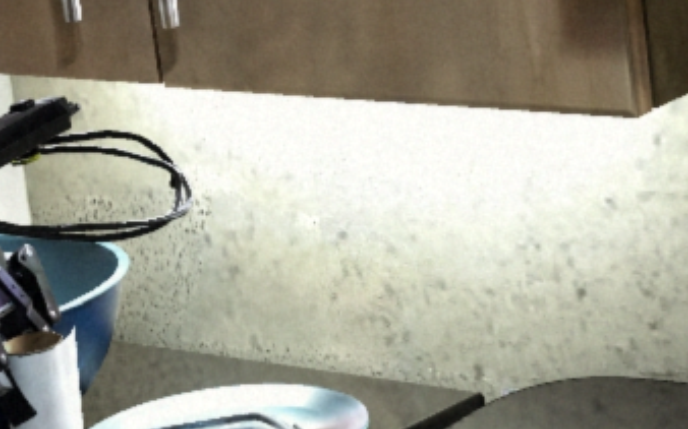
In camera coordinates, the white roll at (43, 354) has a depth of 253 centimeters.
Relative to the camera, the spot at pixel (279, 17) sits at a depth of 254 centimeters.
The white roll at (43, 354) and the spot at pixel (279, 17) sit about 28 centimeters from each other.
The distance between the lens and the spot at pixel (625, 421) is 269 centimeters.
